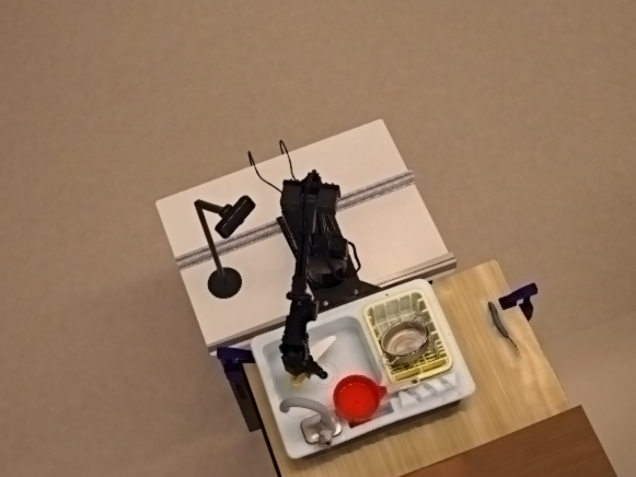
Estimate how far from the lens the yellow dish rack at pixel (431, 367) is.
Approximately 2.31 meters.
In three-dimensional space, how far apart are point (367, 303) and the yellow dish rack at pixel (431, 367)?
Approximately 0.18 meters.
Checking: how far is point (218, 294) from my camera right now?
Approximately 2.49 meters.
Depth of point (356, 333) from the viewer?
Approximately 2.38 meters.
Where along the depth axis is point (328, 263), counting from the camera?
Approximately 2.35 meters.
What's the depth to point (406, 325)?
Approximately 2.34 meters.
